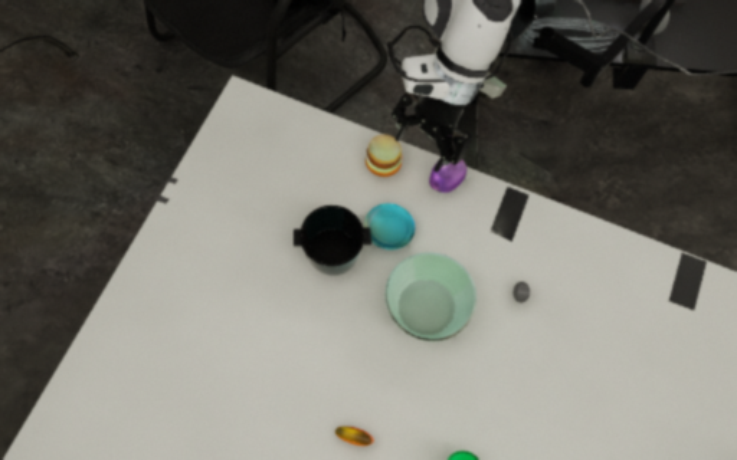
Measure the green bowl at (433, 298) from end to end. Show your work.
Real span ≈ 15.9 cm
Edges: (398, 264), (463, 329)
Span in the image = √((463 - 398)² + (329 - 264)²) = 92 px
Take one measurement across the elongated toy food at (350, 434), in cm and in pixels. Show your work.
Real span ≈ 6.9 cm
Edges: (335, 429), (374, 442)
Span in the image = √((374 - 335)² + (442 - 429)²) = 41 px
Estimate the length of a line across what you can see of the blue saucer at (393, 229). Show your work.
Real span ≈ 9.5 cm
Edges: (380, 204), (400, 248)
Span in the image = √((400 - 380)² + (248 - 204)²) = 48 px
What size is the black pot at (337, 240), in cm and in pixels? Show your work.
Real span ≈ 12.4 cm
Edges: (308, 214), (356, 262)
Span in the image = √((356 - 308)² + (262 - 214)²) = 68 px
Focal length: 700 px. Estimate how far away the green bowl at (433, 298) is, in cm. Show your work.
Distance = focal length · real span / span in the image = 700 · 15.9 / 92 = 121.0 cm
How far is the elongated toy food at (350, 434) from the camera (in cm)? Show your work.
Distance = focal length · real span / span in the image = 700 · 6.9 / 41 = 117.8 cm
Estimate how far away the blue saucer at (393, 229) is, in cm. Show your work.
Distance = focal length · real span / span in the image = 700 · 9.5 / 48 = 138.5 cm
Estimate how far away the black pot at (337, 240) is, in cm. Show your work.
Distance = focal length · real span / span in the image = 700 · 12.4 / 68 = 127.6 cm
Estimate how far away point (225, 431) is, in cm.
119.5
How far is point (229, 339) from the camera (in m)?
1.25
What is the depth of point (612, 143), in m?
2.35
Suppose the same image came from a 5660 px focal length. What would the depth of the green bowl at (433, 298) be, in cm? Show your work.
Distance = focal length · real span / span in the image = 5660 · 15.9 / 92 = 978.2 cm
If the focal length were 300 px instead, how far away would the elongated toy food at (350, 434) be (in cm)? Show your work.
Distance = focal length · real span / span in the image = 300 · 6.9 / 41 = 50.5 cm
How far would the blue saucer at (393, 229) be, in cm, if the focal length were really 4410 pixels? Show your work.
Distance = focal length · real span / span in the image = 4410 · 9.5 / 48 = 872.8 cm
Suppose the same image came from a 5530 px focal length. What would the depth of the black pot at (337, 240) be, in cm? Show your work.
Distance = focal length · real span / span in the image = 5530 · 12.4 / 68 = 1008.4 cm
